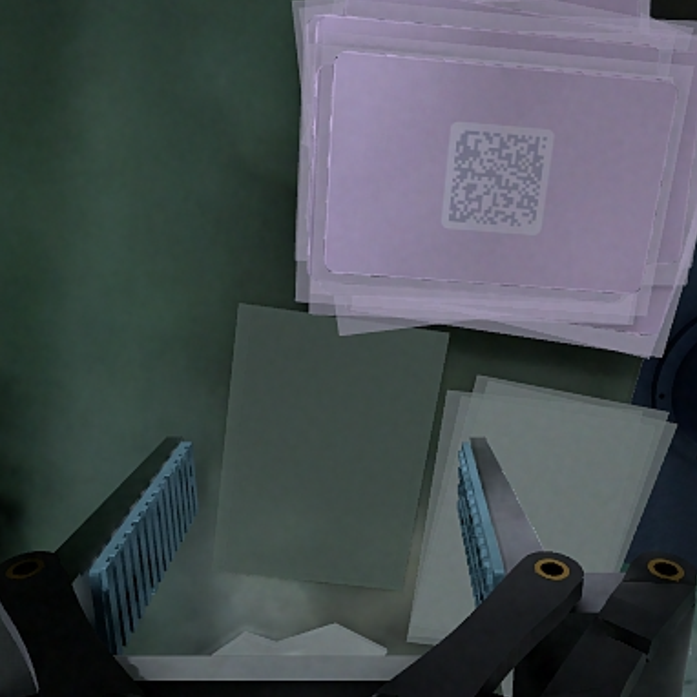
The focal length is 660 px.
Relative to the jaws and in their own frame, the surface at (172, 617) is 56 millimetres to the left, 63 millimetres down and 11 millimetres forward.
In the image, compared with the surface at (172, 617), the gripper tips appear higher.
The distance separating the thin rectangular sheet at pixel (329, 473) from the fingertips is 16 millimetres.
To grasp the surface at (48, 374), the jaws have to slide left.
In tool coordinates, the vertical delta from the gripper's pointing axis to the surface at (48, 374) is 24 millimetres up.
